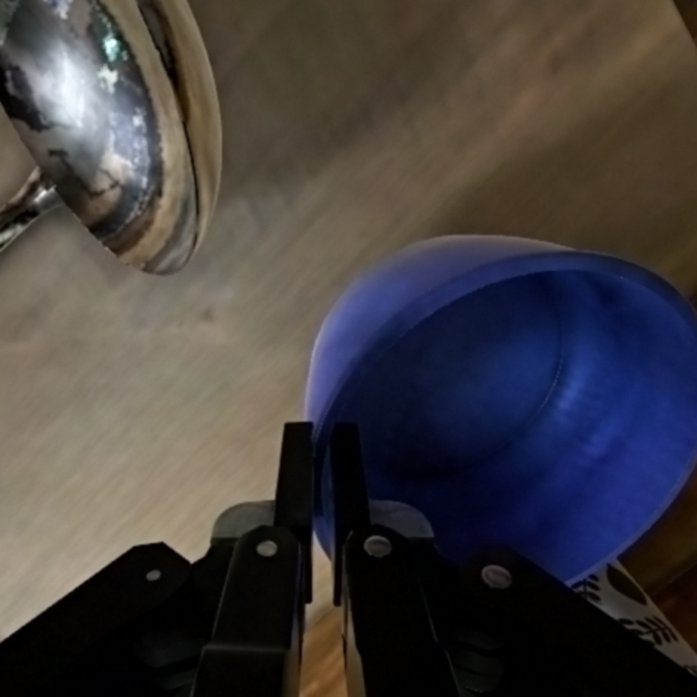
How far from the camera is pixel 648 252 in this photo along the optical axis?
0.234 meters

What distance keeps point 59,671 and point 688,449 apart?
0.154 metres

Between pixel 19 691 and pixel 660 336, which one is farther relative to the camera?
pixel 660 336

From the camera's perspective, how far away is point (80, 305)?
190mm

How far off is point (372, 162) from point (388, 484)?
11.1 centimetres

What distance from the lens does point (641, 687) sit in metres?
0.075

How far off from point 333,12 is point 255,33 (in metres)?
0.025

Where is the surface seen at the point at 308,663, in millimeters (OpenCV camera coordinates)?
(-21, 156, 273)

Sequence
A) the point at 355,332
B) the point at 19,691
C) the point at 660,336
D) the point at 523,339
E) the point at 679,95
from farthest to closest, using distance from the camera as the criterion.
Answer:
the point at 679,95 > the point at 523,339 > the point at 660,336 > the point at 355,332 > the point at 19,691

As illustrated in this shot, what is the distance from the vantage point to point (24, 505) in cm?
21.9

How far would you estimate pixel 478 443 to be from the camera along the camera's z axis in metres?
0.202

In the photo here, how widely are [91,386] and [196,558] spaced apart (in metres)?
0.099

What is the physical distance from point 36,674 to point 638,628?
8.05 inches

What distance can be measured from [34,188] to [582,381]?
0.184 metres

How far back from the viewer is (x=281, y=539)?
0.096m

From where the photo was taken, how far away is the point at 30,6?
0.480 feet

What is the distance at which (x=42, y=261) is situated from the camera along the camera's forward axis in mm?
181

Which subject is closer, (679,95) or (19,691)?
(19,691)

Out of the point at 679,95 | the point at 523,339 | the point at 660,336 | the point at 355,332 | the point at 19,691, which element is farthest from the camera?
the point at 679,95

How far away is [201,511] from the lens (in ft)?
0.789

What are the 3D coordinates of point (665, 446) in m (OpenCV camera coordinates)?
(0.088, 0.028, 0.162)

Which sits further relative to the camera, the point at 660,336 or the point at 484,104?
the point at 484,104

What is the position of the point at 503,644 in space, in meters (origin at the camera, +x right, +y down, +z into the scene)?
(0.024, 0.047, 0.090)
